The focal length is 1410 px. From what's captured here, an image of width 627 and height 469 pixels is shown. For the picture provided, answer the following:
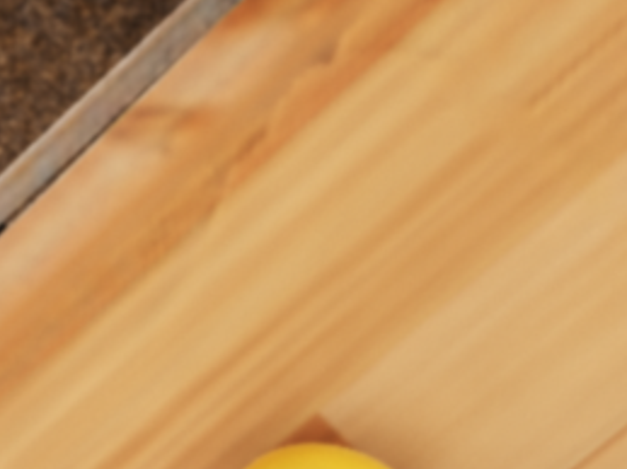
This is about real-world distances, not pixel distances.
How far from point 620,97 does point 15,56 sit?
0.571 meters

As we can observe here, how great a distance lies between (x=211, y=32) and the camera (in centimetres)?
17.9

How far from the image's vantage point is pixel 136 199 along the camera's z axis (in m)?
0.184

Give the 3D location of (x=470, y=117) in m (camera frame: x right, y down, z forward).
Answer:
(0.020, -0.015, 0.180)

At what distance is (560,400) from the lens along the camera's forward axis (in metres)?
0.189

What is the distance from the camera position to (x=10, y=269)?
18.7 centimetres

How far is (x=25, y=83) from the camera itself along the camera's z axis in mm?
717

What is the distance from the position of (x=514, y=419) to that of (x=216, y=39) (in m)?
0.064

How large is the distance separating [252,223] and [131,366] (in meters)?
0.026

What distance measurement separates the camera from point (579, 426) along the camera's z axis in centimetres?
19.0

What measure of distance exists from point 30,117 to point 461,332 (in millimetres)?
563

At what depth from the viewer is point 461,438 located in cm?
19.1

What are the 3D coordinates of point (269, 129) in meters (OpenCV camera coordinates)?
(-0.006, -0.013, 0.181)

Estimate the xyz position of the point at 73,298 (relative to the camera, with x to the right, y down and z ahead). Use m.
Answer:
(-0.032, 0.009, 0.188)

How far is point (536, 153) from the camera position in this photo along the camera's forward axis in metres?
0.181

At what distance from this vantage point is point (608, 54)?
0.581ft

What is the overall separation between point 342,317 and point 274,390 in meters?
0.014

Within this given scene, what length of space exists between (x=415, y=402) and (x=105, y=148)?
0.175 feet
